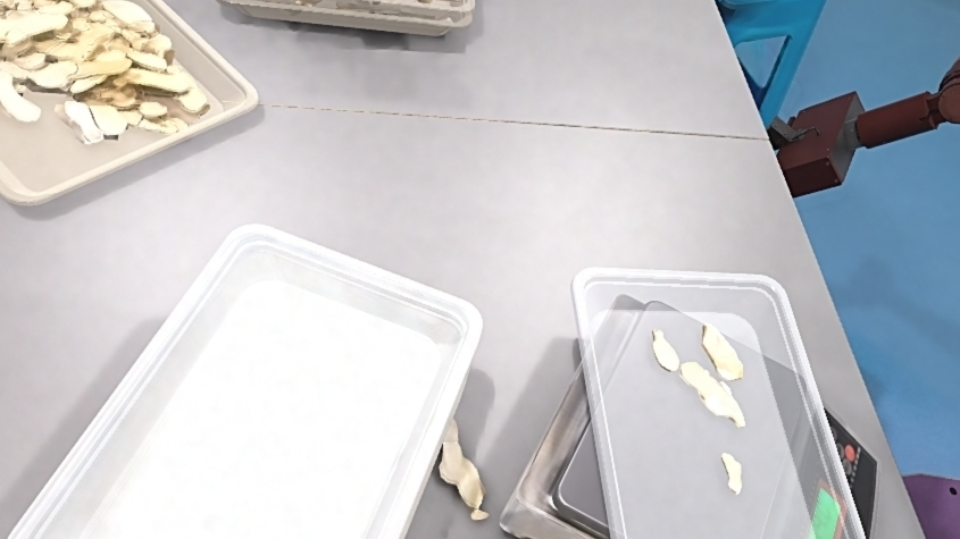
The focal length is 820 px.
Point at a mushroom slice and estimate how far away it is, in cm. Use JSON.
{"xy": [726, 367], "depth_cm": 57.8}
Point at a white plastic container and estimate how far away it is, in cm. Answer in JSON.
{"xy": [280, 414], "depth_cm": 47.1}
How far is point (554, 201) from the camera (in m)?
0.749
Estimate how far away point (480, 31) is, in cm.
84.9
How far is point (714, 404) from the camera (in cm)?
55.8
